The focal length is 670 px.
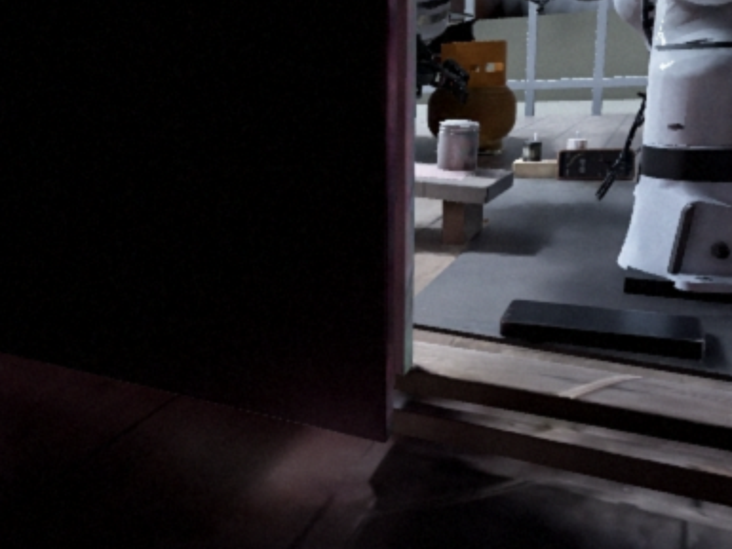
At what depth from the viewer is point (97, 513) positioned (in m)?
0.381

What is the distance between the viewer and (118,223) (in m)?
0.437

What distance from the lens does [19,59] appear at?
429 mm

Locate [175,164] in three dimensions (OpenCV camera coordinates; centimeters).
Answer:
(-11.9, -6.9, 40.3)

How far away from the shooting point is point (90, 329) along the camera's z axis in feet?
1.578

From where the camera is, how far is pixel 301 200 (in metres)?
0.376

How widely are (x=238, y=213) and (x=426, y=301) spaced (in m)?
0.364

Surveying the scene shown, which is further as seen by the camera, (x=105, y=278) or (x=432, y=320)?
(x=432, y=320)

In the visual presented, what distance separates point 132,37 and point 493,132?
1.626 metres

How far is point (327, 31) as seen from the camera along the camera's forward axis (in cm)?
33.9

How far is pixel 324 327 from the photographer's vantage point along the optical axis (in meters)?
0.396

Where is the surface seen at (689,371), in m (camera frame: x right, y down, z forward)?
(0.254, 0.076, 0.564)

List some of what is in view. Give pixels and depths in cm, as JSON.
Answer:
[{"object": "ridged cylinder", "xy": [461, 152], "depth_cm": 99.6}, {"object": "black phone", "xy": [521, 314], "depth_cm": 64.1}]

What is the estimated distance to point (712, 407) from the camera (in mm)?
437

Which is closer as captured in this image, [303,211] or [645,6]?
[303,211]

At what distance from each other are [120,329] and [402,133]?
241 millimetres

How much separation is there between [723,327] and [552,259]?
253 mm

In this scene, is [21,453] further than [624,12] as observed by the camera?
No
